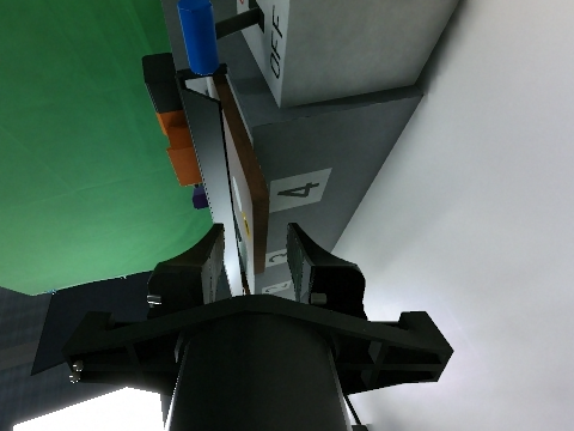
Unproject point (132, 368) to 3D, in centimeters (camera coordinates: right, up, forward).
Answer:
(-6.0, -5.8, 9.7)

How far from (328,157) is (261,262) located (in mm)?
95

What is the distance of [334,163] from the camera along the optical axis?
206 mm

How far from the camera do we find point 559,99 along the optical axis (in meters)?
0.121

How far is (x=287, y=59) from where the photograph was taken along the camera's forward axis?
5.36 inches

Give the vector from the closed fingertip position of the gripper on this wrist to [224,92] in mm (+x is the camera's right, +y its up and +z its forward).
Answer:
(-23, 100, 0)

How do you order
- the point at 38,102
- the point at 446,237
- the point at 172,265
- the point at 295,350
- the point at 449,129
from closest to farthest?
1. the point at 295,350
2. the point at 172,265
3. the point at 449,129
4. the point at 446,237
5. the point at 38,102

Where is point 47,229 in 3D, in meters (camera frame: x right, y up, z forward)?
(-0.572, -0.033, 0.581)

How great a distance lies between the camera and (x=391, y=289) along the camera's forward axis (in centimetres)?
26.4

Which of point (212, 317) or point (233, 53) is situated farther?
point (233, 53)

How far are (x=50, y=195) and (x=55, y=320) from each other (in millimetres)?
1029

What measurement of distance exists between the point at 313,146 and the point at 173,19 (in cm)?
15.5

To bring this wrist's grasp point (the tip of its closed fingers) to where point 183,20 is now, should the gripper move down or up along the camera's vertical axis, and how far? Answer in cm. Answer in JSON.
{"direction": "up", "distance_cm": 11.0}

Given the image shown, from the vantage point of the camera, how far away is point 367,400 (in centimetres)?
38.1

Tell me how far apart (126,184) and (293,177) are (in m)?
0.502

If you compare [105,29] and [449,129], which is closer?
[449,129]

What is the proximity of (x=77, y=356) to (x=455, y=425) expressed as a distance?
26.7 cm

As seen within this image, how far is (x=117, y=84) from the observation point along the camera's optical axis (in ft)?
1.253

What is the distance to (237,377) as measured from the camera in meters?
0.071

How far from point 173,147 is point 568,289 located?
0.871 feet

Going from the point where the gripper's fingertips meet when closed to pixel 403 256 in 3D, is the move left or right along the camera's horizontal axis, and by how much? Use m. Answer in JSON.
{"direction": "right", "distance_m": 0.114}

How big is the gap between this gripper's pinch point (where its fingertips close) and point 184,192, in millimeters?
519

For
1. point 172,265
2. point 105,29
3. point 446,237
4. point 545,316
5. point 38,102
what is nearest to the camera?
point 172,265

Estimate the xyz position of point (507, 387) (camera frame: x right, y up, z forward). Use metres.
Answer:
(0.125, -0.100, 0.175)

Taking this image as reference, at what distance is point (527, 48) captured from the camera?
126 millimetres

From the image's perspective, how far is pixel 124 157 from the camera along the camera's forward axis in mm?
494

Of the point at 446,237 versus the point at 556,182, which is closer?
the point at 556,182
